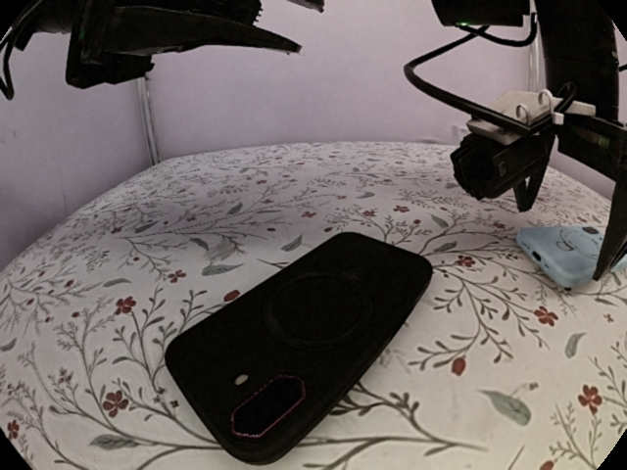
What's the range from the camera to the black phone case seen at <318, 312>? No need to be exact.
5 inches.
What's the range from the camera to the light blue phone case seen at <564, 244>? No need to be exact.
6 inches.
What's the range from the camera to the point at <282, 27>? No need to be exact.
20 inches.
What's the range from the camera to the point at <218, 191>? No need to be exact.
13 inches.
What's the range from the camera to the point at <513, 315>? No need to be exact.
4 inches.
What's the range from the camera to the point at <374, 51>? No need to be exact.
21 inches.
